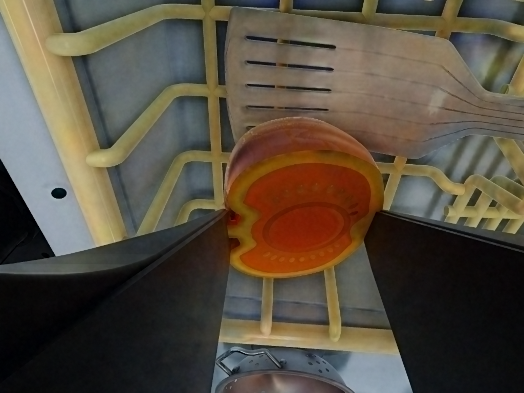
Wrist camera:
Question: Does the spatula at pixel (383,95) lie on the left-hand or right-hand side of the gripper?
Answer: right

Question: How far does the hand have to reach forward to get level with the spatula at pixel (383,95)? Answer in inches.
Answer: 0.9

